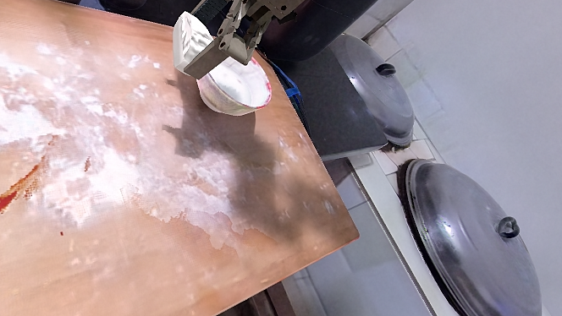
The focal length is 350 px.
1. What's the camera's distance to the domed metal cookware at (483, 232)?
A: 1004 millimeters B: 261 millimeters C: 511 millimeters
A: 1004 millimeters
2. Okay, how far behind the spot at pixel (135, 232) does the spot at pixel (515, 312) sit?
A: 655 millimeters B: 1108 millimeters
A: 655 millimeters
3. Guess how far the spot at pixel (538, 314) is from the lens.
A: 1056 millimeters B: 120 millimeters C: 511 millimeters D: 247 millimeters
A: 1056 millimeters
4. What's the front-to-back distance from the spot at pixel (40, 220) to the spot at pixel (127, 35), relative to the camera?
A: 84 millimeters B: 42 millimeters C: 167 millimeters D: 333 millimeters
C: 167 millimeters
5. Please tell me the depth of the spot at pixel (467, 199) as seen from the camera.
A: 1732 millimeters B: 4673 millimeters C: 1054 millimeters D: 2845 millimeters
C: 1054 millimeters
